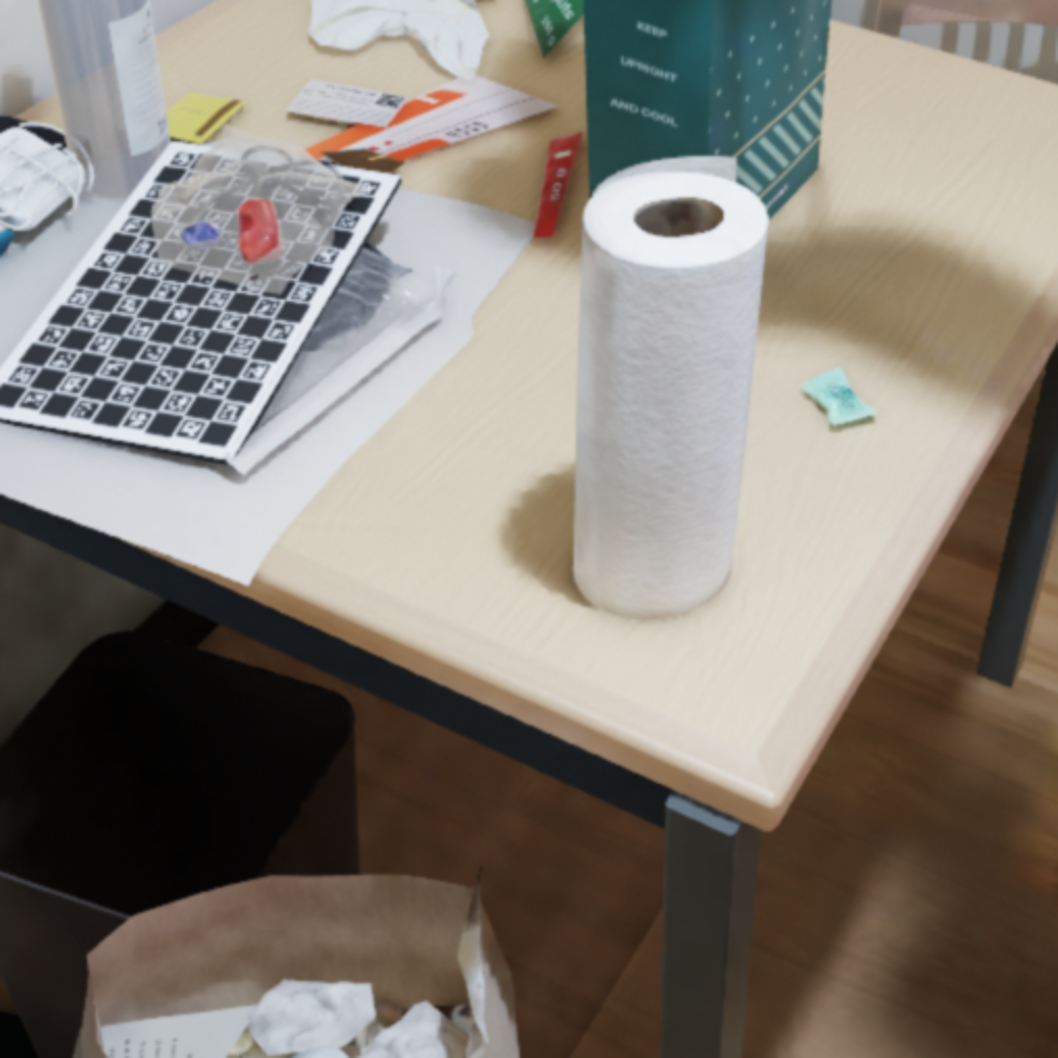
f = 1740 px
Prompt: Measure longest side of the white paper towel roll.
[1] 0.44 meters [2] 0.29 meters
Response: 2

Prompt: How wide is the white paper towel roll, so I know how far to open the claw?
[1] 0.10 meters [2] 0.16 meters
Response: 1

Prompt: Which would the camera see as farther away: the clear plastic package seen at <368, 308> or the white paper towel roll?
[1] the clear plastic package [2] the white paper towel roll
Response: 1

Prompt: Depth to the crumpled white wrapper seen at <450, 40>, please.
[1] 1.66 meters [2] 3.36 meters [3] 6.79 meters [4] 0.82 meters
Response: 1

